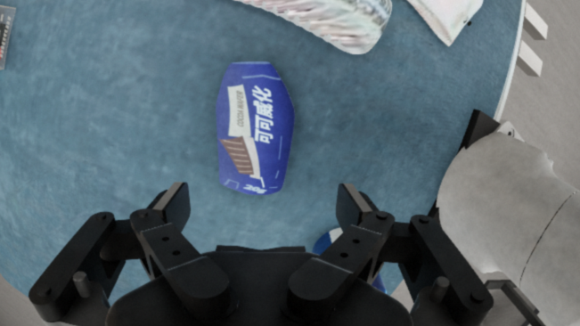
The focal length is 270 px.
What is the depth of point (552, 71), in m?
0.883
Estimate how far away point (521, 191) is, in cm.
15.9
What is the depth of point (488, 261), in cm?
18.6
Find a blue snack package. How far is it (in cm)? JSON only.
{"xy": [240, 125], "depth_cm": 22.9}
